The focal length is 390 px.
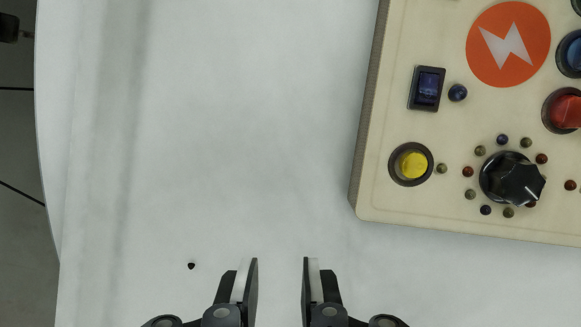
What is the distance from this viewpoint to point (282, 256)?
0.245 meters

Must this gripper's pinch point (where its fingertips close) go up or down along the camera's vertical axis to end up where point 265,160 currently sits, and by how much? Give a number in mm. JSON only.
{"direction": "up", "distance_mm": 52}

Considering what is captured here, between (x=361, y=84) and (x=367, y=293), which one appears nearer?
(x=361, y=84)

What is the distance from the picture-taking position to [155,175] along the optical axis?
0.773 feet

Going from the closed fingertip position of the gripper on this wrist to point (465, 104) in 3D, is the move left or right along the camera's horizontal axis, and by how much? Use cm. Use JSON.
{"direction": "right", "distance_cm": 9.3}

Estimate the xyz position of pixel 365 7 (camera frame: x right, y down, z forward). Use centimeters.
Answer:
(4.1, -8.6, 21.6)

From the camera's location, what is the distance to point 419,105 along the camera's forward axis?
0.635 feet

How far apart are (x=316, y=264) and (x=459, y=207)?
3.54 inches

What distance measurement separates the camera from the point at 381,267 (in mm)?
246

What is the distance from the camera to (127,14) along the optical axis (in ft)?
0.676

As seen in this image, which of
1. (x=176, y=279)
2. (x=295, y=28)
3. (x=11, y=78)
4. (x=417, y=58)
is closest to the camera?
(x=417, y=58)

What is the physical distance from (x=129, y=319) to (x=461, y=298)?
0.216 meters

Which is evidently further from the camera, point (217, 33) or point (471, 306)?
point (471, 306)

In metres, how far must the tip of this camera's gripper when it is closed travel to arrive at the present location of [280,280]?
0.075

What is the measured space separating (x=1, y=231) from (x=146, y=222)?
103.9cm

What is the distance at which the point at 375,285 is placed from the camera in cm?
24.9

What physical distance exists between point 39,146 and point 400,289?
24.2cm

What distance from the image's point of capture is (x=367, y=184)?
0.203 meters

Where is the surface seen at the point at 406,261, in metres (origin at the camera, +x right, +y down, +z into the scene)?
(0.073, 0.062, 0.245)

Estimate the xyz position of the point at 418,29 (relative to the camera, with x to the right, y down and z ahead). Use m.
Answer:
(0.062, -0.065, 0.188)

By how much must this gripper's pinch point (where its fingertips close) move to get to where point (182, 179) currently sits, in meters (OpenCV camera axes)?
(-0.060, -0.041, 0.059)

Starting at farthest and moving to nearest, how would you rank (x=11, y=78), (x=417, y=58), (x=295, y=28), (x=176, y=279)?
(x=11, y=78), (x=176, y=279), (x=295, y=28), (x=417, y=58)

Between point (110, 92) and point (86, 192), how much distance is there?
0.056 meters

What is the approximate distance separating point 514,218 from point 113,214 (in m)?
0.227

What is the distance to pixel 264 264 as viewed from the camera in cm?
24.7

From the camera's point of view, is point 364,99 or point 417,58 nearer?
point 417,58

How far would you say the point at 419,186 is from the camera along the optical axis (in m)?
0.203
